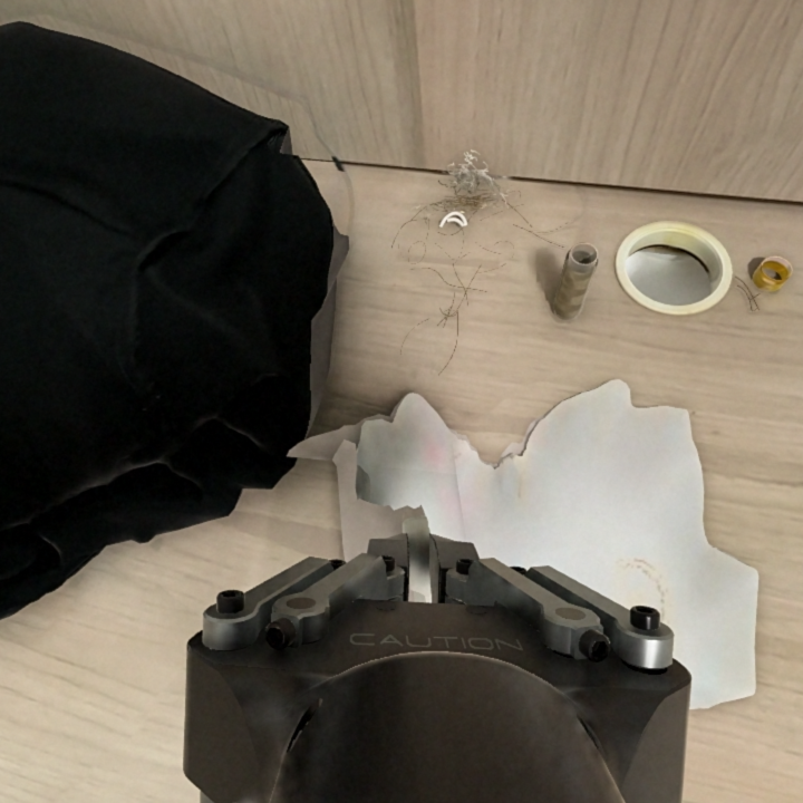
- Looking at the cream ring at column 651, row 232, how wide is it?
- 7.3 cm
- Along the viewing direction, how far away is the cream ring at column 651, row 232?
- 41.7 cm
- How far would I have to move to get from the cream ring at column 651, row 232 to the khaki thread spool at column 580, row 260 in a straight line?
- 9.2 cm
